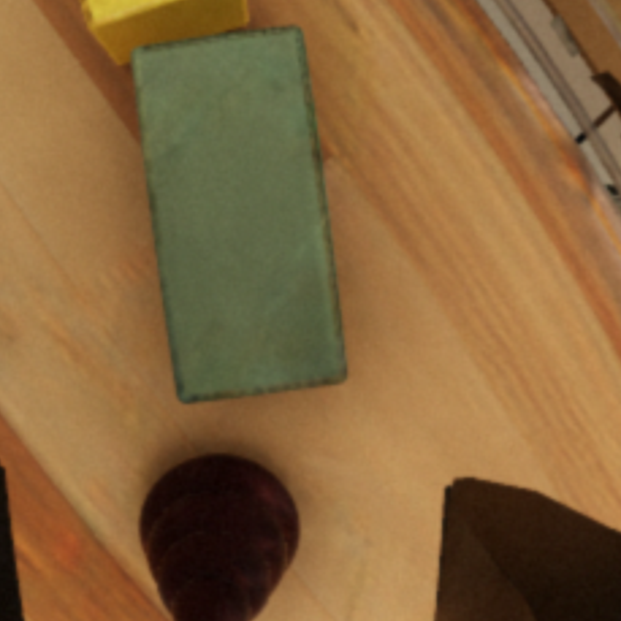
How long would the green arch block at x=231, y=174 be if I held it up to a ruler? 6.0 centimetres
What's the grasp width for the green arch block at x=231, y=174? 2.9 centimetres
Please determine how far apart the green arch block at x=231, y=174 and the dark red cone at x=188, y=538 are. 6.3 centimetres
